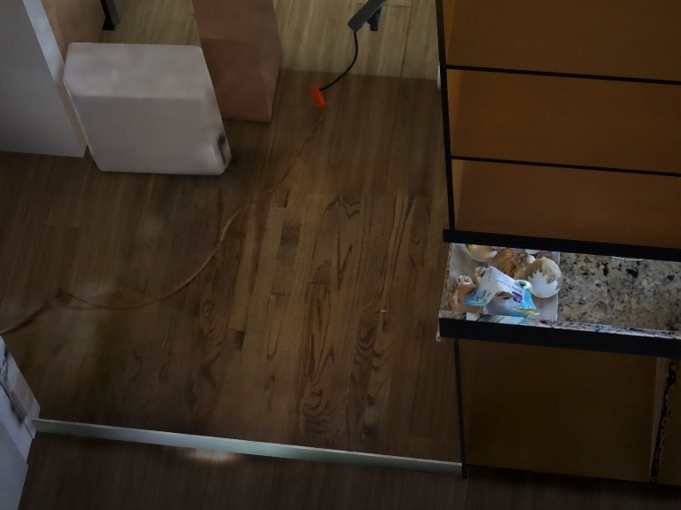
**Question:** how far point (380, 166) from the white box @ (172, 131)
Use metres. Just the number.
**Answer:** 0.68

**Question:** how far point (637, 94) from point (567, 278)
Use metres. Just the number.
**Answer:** 0.84

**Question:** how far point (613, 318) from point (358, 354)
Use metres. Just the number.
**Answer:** 1.21

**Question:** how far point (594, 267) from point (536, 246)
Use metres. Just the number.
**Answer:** 0.55

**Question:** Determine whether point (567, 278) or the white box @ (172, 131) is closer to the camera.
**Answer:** point (567, 278)

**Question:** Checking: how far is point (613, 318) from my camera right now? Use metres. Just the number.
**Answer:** 4.38

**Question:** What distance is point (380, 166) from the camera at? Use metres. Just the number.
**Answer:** 5.73

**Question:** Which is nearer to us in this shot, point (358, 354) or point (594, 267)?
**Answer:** point (594, 267)

